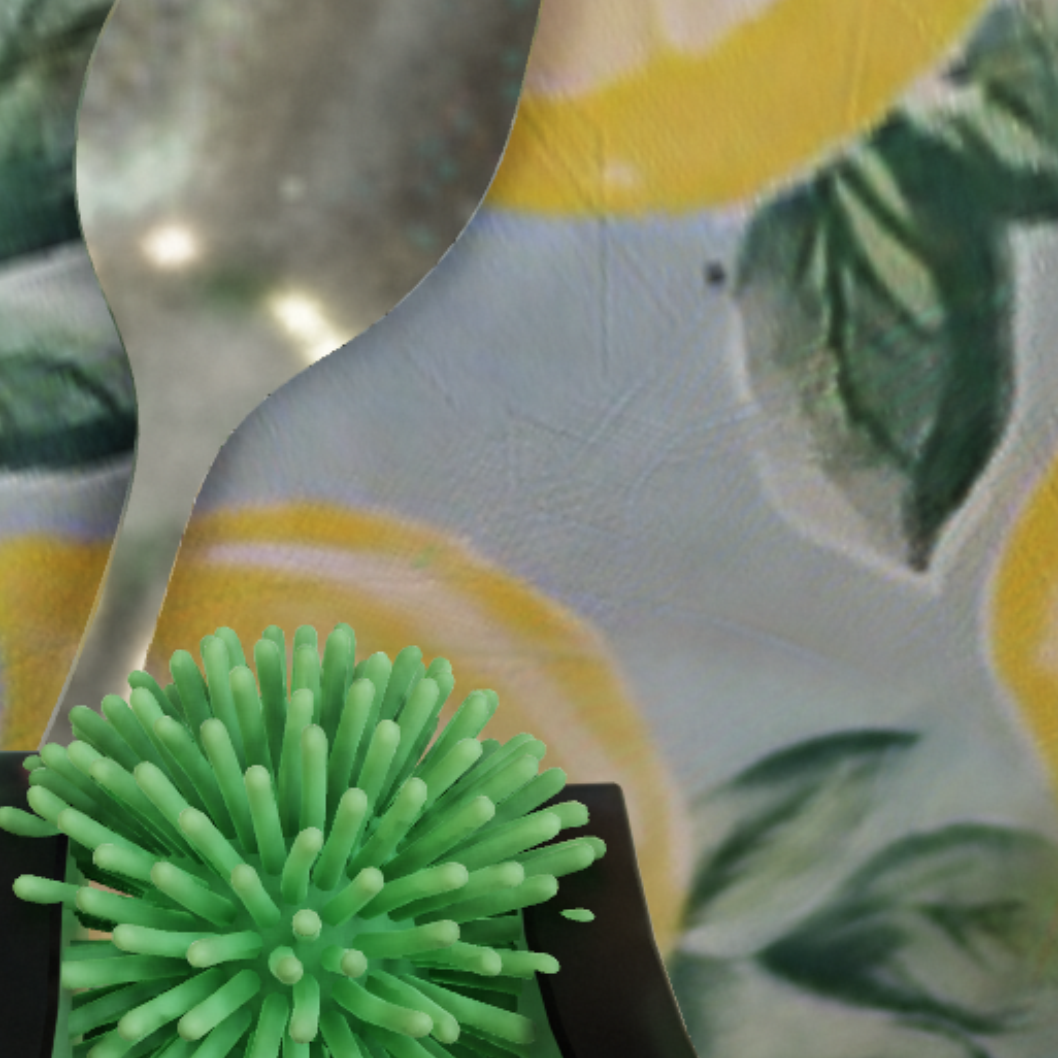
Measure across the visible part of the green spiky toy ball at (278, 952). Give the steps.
Actual size ~ 2.8 cm
Edge pixels: (72, 997), (556, 892)
Size in the image = sqrt((556 - 72)**2 + (997 - 892)**2) = 495 px
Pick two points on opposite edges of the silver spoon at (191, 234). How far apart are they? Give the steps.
Actual size ~ 3.2 cm
Edge pixels: (72, 175), (372, 325)
Size in the image = sqrt((372 - 72)**2 + (325 - 175)**2) = 335 px
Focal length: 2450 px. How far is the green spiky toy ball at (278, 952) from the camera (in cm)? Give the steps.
Depth = focal length * actual size / size in the image = 2450 * 2.8 / 495 = 13.9 cm
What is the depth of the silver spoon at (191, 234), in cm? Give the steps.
Depth = focal length * actual size / size in the image = 2450 * 3.2 / 335 = 23.4 cm
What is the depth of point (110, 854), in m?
0.131
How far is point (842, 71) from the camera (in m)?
0.225
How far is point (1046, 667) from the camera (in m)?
0.252
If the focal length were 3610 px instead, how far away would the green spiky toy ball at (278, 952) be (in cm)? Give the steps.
Depth = focal length * actual size / size in the image = 3610 * 2.8 / 495 = 20.4 cm
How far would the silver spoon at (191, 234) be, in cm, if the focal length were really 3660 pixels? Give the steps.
Depth = focal length * actual size / size in the image = 3660 * 3.2 / 335 = 35.0 cm
